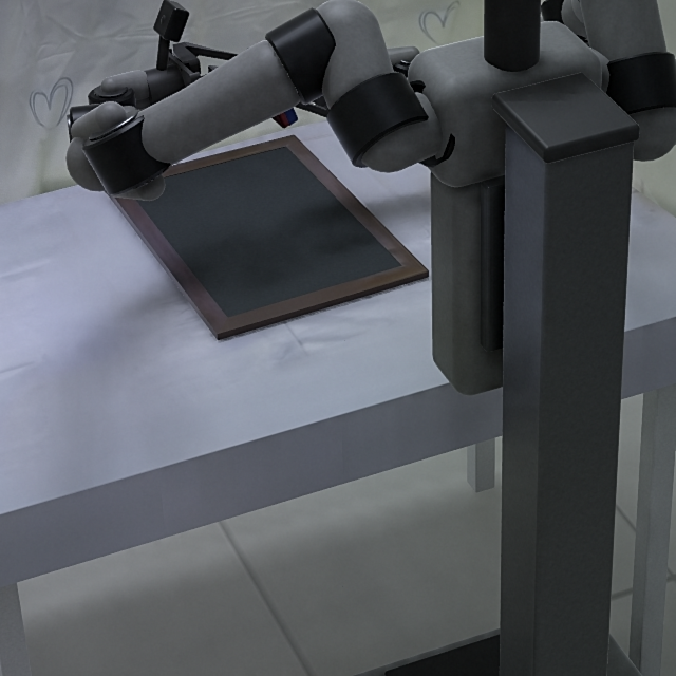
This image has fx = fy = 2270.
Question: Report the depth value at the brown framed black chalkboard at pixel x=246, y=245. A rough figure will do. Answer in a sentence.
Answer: The camera is separated from the brown framed black chalkboard at pixel x=246, y=245 by 3.0 metres.

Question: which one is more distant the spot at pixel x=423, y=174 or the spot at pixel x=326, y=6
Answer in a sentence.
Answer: Between the spot at pixel x=423, y=174 and the spot at pixel x=326, y=6, the one lying at greater depth is the spot at pixel x=423, y=174.

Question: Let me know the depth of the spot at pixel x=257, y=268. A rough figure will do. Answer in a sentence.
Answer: From the viewpoint of this photo, the spot at pixel x=257, y=268 is 3.0 metres away.

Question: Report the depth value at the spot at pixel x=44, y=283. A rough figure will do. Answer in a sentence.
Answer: The distance between the camera and the spot at pixel x=44, y=283 comes out to 3.0 metres.

